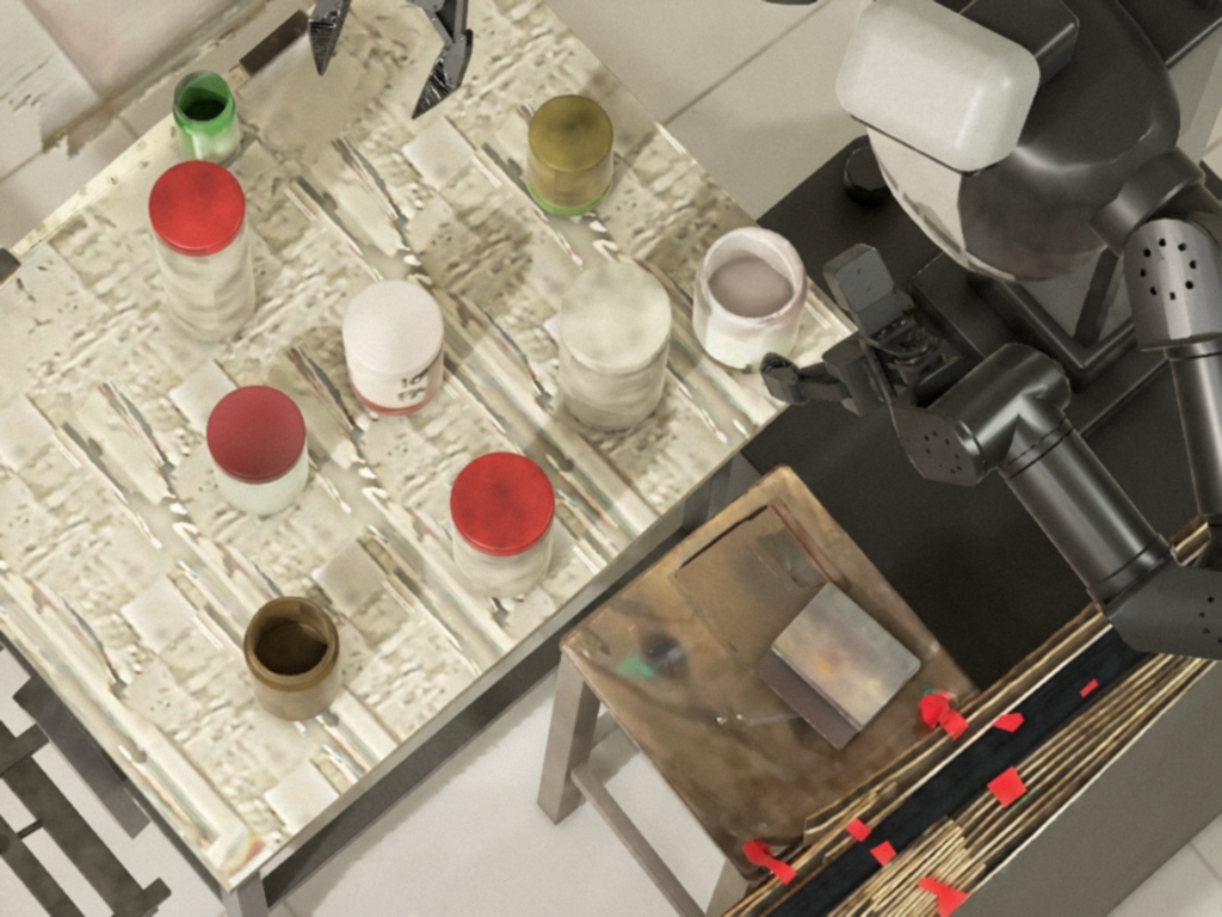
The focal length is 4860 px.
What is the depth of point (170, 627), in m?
4.561
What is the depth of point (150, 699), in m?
4.540
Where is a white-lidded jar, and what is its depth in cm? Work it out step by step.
Location: (407, 352)
Edges: (345, 347), (443, 347)
Span in the image = 443 - 345 = 98 px
Physical span: about 9.2 cm
Depth = focal length * physical span / span in the image = 4860 * 9.2 / 98 = 456.2 cm
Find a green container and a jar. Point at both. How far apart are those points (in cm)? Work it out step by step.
Green container: pixel (215, 114), depth: about 464.2 cm
Jar: pixel (619, 301), depth: about 445.5 cm
Offset in the image plane: about 42.8 cm
Depth offset = 464.2 - 445.5 = 18.7 cm
Total distance = sqrt(offset in the image plane^2 + depth offset^2) = sqrt(42.8^2 + 18.7^2) = 46.7 cm
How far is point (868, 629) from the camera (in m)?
4.598
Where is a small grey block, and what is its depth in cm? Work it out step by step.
Location: (832, 646)
Edges: (790, 624), (881, 707)
Span in the image = sqrt((881 - 790)^2 + (707 - 624)^2) = 123 px
Physical span: about 11.7 cm
Depth = focal length * physical span / span in the image = 4860 * 11.7 / 123 = 462.3 cm
